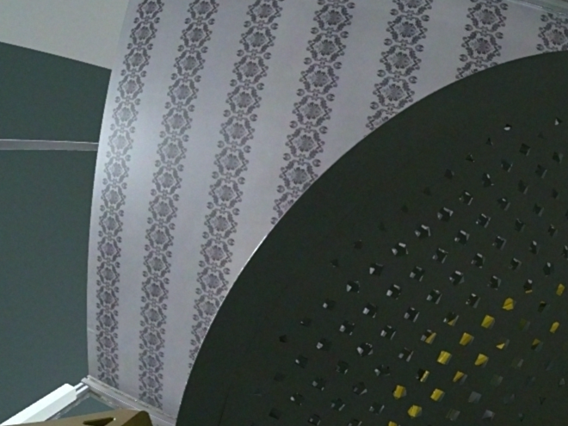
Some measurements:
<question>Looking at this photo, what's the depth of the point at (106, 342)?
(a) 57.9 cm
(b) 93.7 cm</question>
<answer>(b) 93.7 cm</answer>
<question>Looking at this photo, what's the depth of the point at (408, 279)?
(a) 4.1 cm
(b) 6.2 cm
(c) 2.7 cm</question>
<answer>(b) 6.2 cm</answer>
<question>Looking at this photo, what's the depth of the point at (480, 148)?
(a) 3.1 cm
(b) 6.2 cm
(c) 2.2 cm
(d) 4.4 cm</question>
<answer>(b) 6.2 cm</answer>
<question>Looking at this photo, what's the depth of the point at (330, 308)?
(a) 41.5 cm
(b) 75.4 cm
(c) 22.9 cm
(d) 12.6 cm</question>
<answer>(d) 12.6 cm</answer>
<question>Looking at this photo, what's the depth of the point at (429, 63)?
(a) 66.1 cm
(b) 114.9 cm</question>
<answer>(a) 66.1 cm</answer>
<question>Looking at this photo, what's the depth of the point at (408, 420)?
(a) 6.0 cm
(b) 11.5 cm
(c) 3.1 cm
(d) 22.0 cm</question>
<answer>(a) 6.0 cm</answer>
